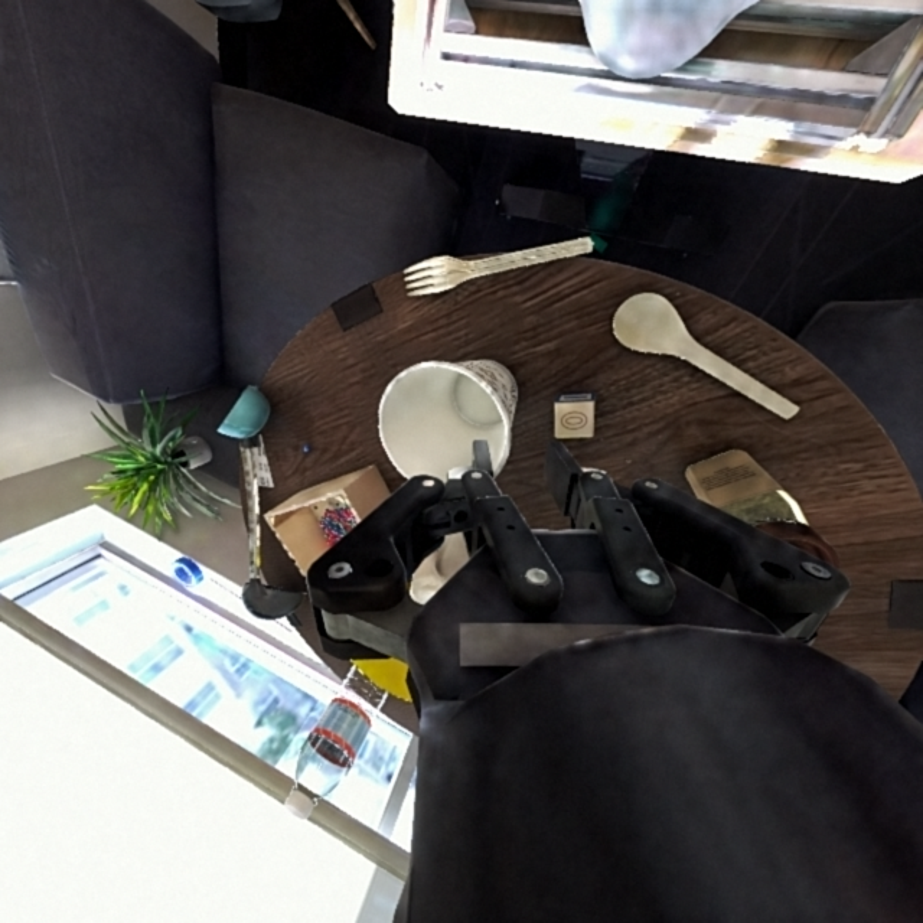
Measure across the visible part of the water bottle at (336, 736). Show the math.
Actual size ≈ 6.1 cm
Endpoints: (316, 723), (358, 750)
Size in pixels = √((358 − 316)² + (750 − 723)²) = 50 px
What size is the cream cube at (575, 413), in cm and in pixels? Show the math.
Actual size ≈ 3.6 cm
Endpoints: (575, 394), (575, 438)
Size in pixels = 438 − 394 = 44 px
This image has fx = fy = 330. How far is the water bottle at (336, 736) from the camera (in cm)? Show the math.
Depth = focal length × actual size / size in pixels = 330 × 6.1 / 50 = 40.3 cm
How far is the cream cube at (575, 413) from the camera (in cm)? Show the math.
Depth = focal length × actual size / size in pixels = 330 × 3.6 / 44 = 27.0 cm
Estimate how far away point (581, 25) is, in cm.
36.7
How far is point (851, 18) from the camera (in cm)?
29.5
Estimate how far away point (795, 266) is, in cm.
93.7
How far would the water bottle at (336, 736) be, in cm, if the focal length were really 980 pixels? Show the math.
Depth = focal length × actual size / size in pixels = 980 × 6.1 / 50 = 119.6 cm
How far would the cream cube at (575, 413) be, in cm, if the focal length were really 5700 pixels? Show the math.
Depth = focal length × actual size / size in pixels = 5700 × 3.6 / 44 = 466.4 cm
